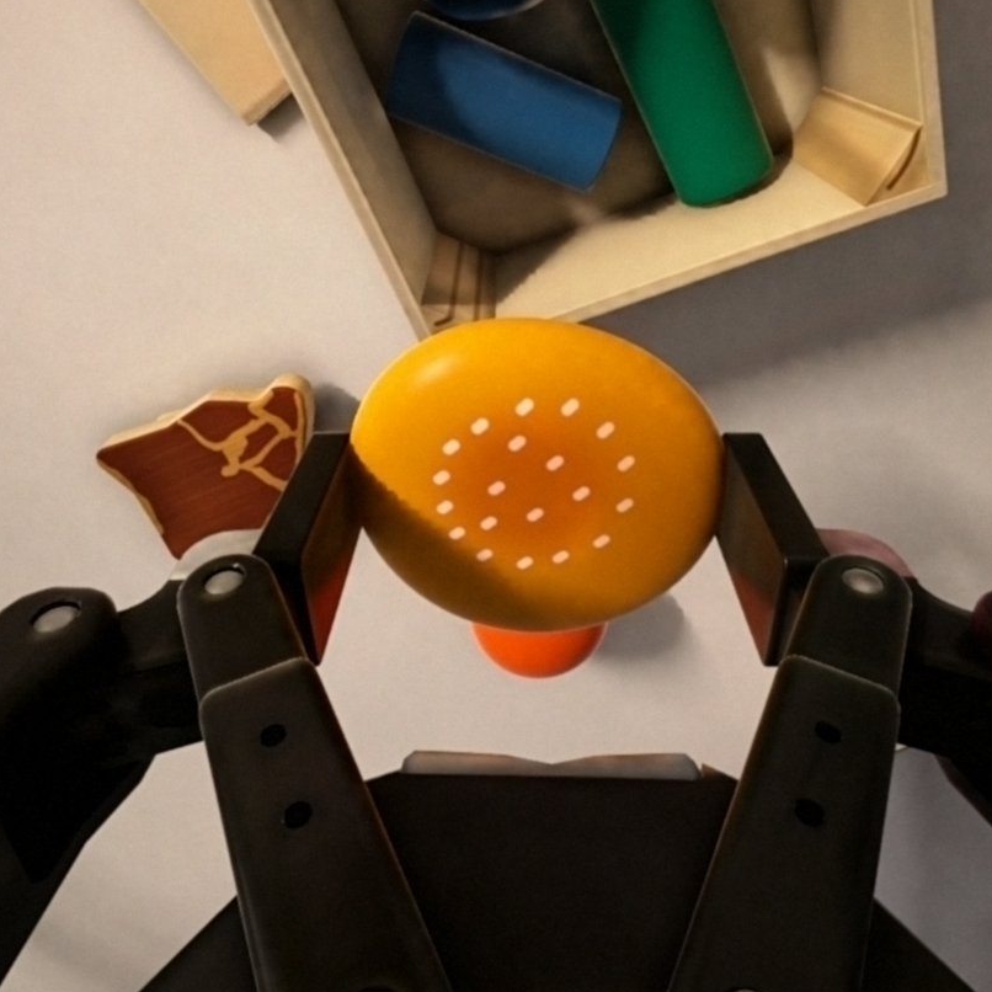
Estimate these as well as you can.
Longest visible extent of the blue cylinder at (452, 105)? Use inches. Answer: 2.4
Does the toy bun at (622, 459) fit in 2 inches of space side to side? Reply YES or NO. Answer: NO.
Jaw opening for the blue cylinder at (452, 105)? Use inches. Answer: 1.0
